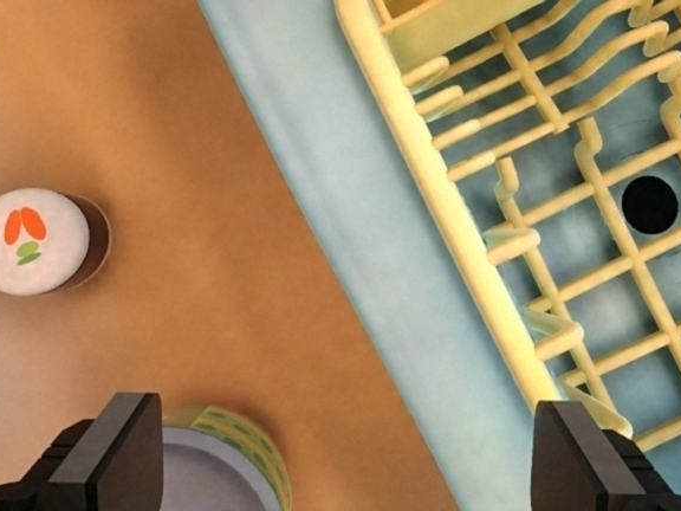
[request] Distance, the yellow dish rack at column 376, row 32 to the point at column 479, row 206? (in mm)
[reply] It's about 79 mm.
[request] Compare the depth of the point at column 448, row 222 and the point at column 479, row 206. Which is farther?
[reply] The point at column 479, row 206.
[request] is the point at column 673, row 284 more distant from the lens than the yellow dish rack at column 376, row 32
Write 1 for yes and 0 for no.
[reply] 1
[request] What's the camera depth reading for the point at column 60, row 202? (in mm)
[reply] I'd estimate 260 mm.
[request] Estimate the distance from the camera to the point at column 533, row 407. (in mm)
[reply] Its depth is about 202 mm.
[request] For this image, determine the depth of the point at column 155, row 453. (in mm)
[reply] About 149 mm.
